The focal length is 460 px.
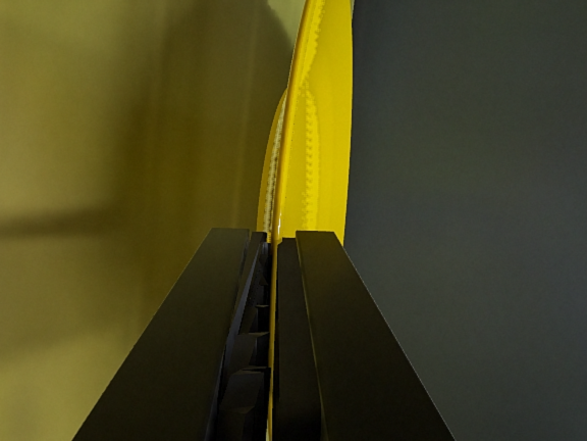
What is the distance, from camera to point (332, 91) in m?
0.167

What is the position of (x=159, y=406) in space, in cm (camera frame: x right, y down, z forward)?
(-0.9, 1.3, 3.1)

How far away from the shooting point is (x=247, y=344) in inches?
1.58

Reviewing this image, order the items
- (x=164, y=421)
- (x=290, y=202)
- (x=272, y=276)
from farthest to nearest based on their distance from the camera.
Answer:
1. (x=290, y=202)
2. (x=272, y=276)
3. (x=164, y=421)

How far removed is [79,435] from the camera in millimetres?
27

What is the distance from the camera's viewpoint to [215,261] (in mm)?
60

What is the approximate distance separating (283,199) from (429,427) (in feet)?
0.152

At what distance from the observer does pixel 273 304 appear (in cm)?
7.3

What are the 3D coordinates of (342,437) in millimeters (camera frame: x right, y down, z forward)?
(3, 13, 29)

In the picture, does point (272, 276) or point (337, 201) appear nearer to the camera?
point (272, 276)

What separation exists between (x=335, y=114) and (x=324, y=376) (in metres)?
0.153

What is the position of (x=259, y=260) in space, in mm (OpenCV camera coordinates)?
(-5, 6, 63)

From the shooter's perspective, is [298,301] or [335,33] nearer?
[298,301]

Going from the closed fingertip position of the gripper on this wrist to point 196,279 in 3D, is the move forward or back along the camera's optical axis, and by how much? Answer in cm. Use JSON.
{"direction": "back", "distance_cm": 2.6}

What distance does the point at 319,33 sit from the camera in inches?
4.84

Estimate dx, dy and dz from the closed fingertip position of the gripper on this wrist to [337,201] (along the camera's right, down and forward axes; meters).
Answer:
(0.023, -0.024, 0.122)

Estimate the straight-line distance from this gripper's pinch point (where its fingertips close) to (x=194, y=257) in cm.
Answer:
2.4

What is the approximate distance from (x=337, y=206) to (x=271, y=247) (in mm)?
133

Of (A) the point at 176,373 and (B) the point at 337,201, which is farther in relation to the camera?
(B) the point at 337,201

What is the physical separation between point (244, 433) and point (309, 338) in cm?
1.2

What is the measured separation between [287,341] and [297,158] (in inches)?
3.66

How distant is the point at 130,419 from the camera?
29 millimetres

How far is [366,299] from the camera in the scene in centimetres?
5.0

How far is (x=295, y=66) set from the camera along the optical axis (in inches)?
3.00

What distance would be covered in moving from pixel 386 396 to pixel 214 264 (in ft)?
0.101

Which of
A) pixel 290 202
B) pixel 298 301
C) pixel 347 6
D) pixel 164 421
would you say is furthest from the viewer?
pixel 347 6
